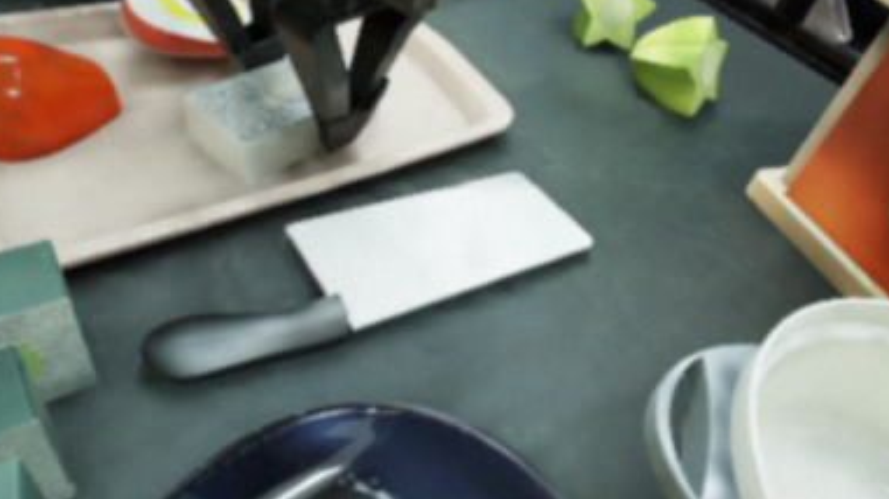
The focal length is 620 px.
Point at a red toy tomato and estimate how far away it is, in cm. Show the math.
Position in the image: (8, 73)
Endpoints: (6, 162), (43, 44)
Size in pixels = √((43 − 6)² + (162 − 44)²) = 124 px
Real size ≈ 4.6 cm
Depth = focal length × real size ÷ size in pixels = 620 × 4.6 ÷ 124 = 23.0 cm
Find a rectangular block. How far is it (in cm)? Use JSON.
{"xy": [232, 122], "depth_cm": 22.4}
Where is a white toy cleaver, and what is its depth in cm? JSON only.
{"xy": [423, 243], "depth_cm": 22.1}
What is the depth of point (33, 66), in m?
0.22
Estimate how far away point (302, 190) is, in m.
0.22
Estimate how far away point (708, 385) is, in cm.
14.6
